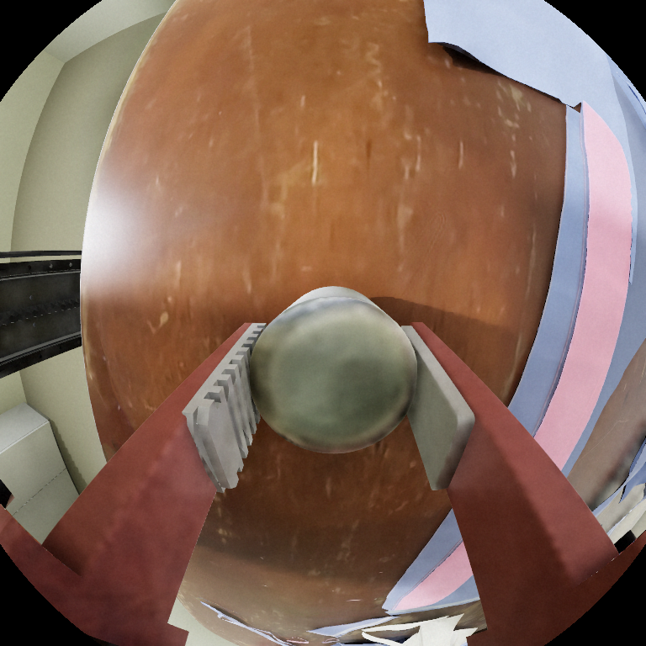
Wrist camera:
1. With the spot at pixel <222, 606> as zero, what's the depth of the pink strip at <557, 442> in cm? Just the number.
-7.0
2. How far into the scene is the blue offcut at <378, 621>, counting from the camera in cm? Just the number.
16.9
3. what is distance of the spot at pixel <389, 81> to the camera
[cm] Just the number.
8.6
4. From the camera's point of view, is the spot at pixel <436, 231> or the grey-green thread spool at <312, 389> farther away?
spot at pixel <436, 231>
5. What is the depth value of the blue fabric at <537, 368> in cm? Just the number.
10.6
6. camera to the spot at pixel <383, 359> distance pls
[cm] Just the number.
5.5
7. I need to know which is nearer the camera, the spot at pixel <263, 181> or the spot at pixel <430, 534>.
spot at pixel <263, 181>
